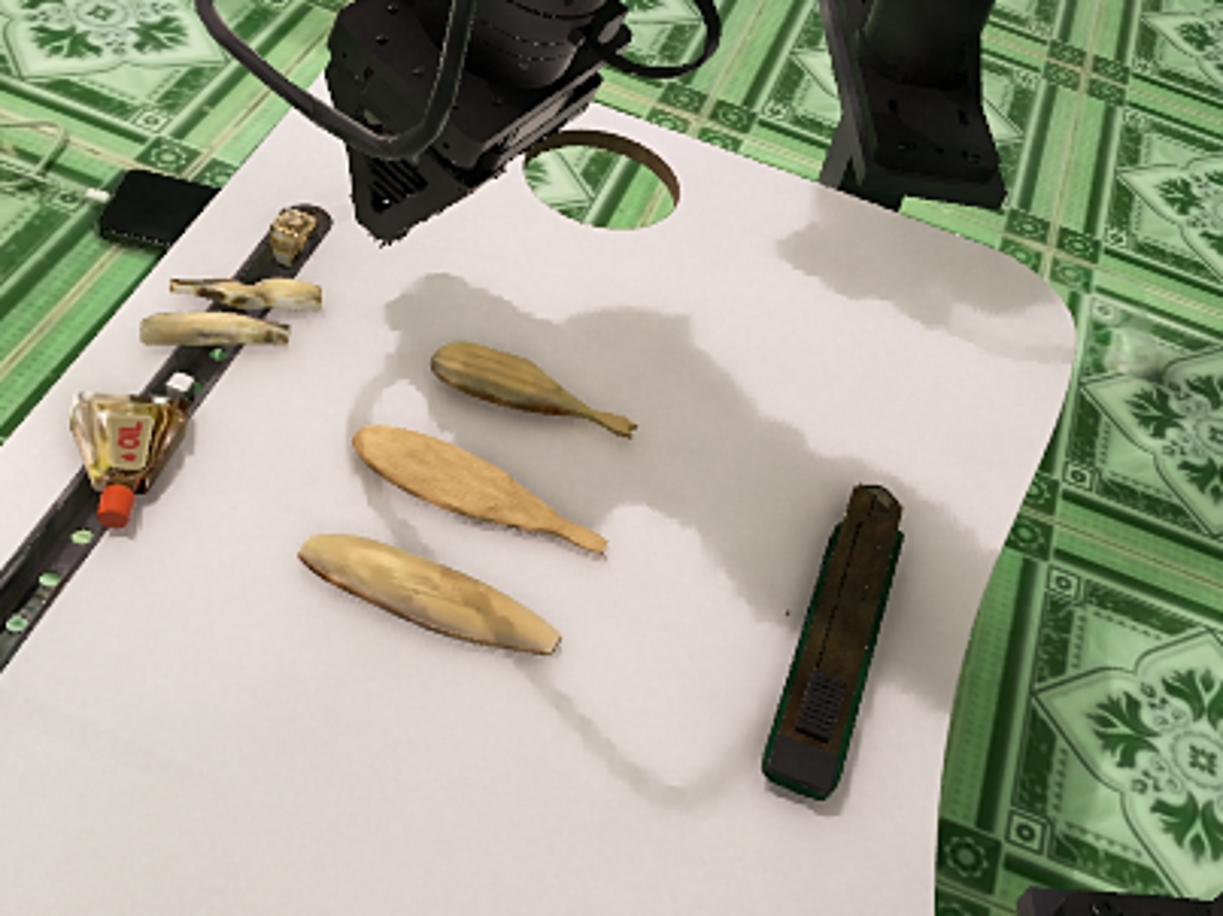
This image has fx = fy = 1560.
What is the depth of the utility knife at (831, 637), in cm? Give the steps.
True size ≈ 2.8 cm
Edges: (801, 628), (873, 650)
Size in the image = √((873 − 801)² + (650 − 628)²) = 75 px
Distance from the camera = focal length × true size ÷ size in the image = 1560 × 2.8 ÷ 75 = 58.2 cm
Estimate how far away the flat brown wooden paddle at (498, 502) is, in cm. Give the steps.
True size ≈ 10.9 cm
Edges: (355, 431), (602, 554)
Size in the image = √((602 − 355)² + (554 − 431)²) = 276 px
Distance from the camera = focal length × true size ÷ size in the image = 1560 × 10.9 ÷ 276 = 61.6 cm
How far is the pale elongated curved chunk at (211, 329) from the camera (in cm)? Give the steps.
True size ≈ 5.9 cm
Edges: (140, 329), (291, 329)
Size in the image = 291 − 140 = 151 px
Distance from the camera = focal length × true size ÷ size in the image = 1560 × 5.9 ÷ 151 = 61.0 cm
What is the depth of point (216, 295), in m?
0.65
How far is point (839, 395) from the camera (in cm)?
69.6
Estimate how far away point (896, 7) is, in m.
0.85
